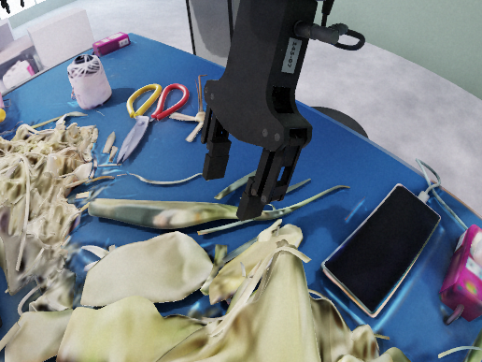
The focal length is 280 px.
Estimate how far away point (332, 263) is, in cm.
25.3
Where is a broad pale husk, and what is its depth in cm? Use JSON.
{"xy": [166, 256], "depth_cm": 27.7}
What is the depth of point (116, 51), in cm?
71.9
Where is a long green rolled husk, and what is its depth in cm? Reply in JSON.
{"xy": [175, 217], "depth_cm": 29.8}
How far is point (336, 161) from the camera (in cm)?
36.1
